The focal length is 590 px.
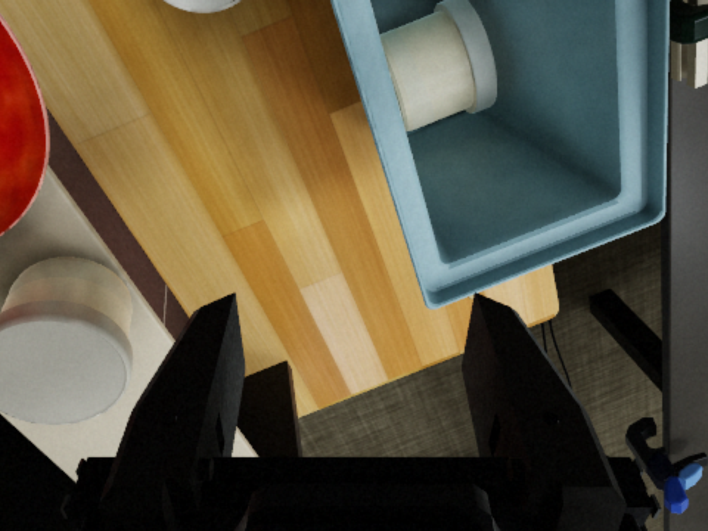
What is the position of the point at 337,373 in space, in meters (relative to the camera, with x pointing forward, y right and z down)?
(0.445, -0.013, 0.082)

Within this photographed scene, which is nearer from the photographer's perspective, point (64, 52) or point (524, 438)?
point (524, 438)

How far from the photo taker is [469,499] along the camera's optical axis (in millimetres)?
69

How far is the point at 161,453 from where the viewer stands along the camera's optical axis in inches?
3.81

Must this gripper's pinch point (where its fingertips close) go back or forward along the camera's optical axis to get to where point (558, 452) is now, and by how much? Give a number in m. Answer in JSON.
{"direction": "back", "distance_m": 0.044}

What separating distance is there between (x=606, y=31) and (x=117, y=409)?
23.6 cm

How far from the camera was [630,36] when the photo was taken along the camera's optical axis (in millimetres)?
203

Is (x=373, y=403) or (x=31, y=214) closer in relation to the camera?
(x=31, y=214)

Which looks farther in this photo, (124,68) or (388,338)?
(388,338)

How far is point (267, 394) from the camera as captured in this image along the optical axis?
1.330 ft

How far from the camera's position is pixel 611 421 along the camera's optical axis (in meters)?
1.843

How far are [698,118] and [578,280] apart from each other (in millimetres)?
1093

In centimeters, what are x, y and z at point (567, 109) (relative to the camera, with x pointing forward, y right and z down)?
(25.3, 9.1, -6.7)

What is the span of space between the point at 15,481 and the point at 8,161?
129 millimetres

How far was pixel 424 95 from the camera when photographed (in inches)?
10.95

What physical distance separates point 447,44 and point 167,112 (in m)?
0.149

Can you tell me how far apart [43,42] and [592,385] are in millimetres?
1733

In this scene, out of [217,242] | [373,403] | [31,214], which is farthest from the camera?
[373,403]

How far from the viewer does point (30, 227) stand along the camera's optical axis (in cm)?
18.9

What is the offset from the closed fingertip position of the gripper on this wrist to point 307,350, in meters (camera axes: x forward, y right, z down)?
(0.283, -0.034, 0.046)

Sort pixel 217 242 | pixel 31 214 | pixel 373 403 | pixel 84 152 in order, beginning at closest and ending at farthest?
1. pixel 31 214
2. pixel 84 152
3. pixel 217 242
4. pixel 373 403

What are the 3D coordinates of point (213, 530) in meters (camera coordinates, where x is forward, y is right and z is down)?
(0.104, -0.025, 0.047)

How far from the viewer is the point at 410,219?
0.225 m

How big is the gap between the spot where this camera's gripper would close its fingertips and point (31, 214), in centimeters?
11.8

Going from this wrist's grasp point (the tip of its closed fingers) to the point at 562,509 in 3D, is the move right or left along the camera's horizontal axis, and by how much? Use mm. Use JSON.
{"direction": "right", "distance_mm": 33}

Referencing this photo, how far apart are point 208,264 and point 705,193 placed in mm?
395

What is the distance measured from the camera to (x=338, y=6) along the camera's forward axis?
16.8 centimetres
